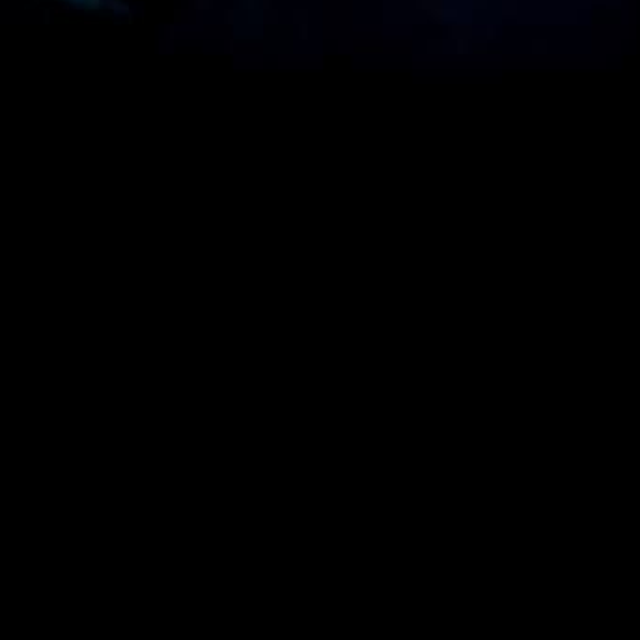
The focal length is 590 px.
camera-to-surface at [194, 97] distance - 14 centimetres
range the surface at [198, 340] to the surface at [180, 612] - 5 centimetres
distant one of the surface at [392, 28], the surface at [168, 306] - the surface at [392, 28]
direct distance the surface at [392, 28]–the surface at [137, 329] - 9 centimetres
